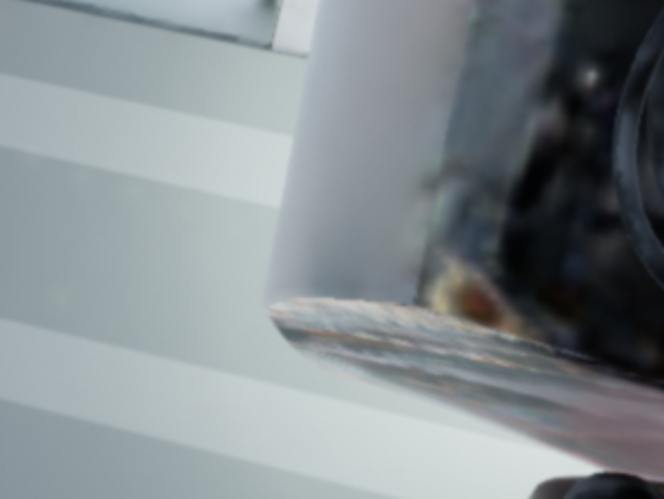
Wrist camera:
The spot at (590, 129) lies at roughly 92 mm from the camera.
As the crow flies, the spot at (444, 155) to the spot at (82, 103) is 230 mm.
From where the picture was taken, the spot at (523, 365) is about 102 mm away.
As the crow flies, the spot at (232, 48) to the spot at (590, 129) is 227 mm.
The spot at (172, 146) lies at a distance from the spot at (523, 365) of about 216 mm.
